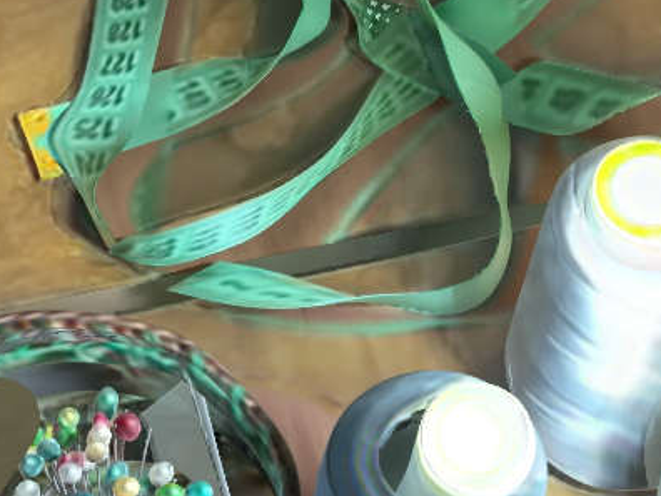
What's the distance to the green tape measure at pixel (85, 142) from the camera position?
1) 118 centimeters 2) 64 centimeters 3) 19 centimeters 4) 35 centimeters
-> 1
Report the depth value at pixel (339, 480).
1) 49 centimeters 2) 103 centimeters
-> 2
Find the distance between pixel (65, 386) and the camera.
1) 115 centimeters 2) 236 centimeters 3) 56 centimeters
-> 1
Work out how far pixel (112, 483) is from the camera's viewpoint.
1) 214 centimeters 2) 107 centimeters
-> 2
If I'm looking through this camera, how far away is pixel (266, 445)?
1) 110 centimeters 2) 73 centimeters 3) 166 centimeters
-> 1
